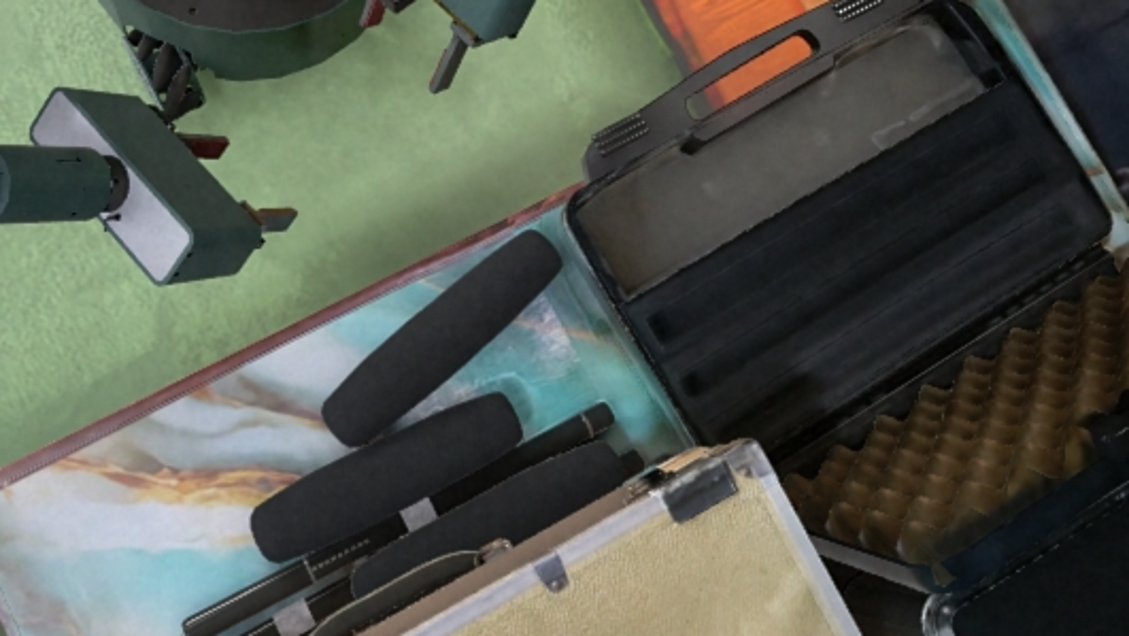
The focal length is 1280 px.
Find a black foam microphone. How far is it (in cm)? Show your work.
Pixel: (456, 335)
Opposite edges: (330, 431), (554, 244)
Span in the image = sqrt((554 - 330)**2 + (431 - 244)**2) = 292 px
Real span ~ 22.8 cm
Distance = focal length * real span / span in the image = 1280 * 22.8 / 292 = 99.9 cm
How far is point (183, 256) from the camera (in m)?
0.79
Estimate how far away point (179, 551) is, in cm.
97.9
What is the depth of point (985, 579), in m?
0.79
